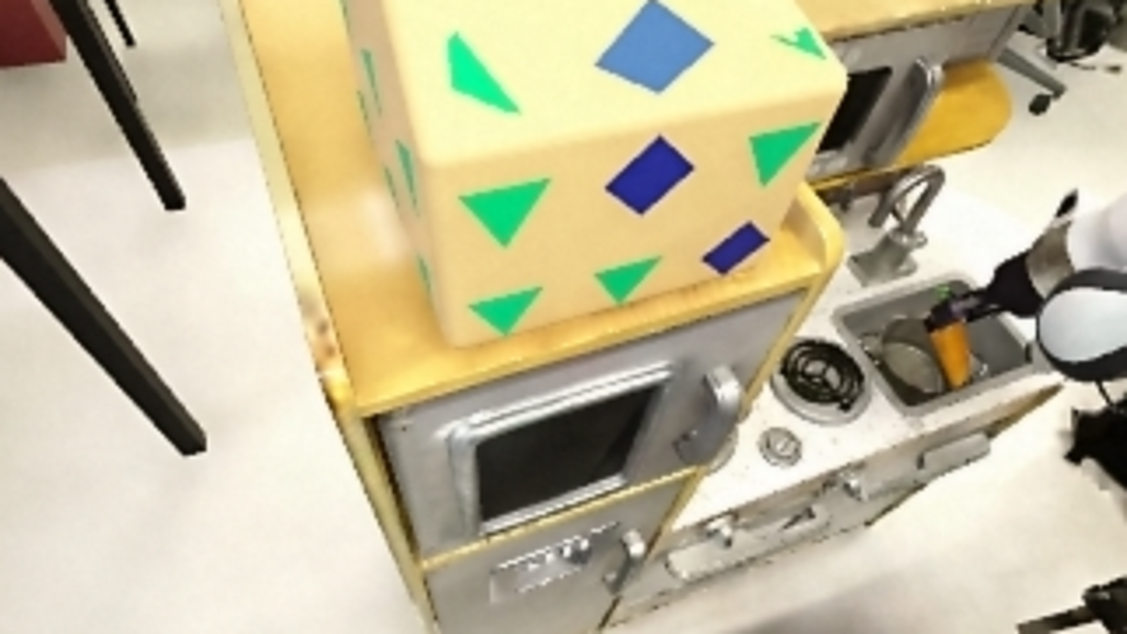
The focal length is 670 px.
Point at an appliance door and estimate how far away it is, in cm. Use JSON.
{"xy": [596, 446], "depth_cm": 46.3}
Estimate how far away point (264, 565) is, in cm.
125.5
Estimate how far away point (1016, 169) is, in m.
2.030
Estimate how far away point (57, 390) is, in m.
1.407
